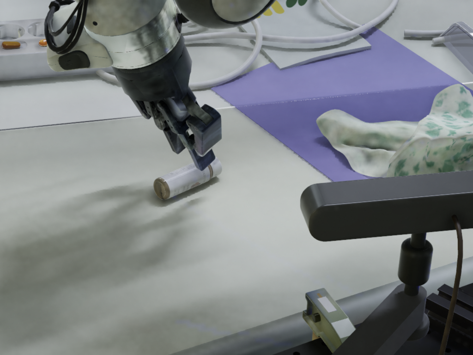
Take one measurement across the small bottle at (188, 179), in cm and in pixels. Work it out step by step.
Real span ≈ 2.4 cm
Opposite edges: (183, 166), (192, 188)
Span in pixels = √((192 − 183)² + (188 − 166)²) = 24 px
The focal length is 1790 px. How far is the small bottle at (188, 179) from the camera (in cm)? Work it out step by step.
Depth = focal length × real span / span in pixels = 1790 × 2.4 / 24 = 179.0 cm
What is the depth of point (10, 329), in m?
1.644
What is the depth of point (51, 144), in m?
1.915
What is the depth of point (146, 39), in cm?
165.9
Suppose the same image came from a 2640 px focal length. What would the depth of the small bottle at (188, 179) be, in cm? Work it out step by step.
Depth = focal length × real span / span in pixels = 2640 × 2.4 / 24 = 264.0 cm
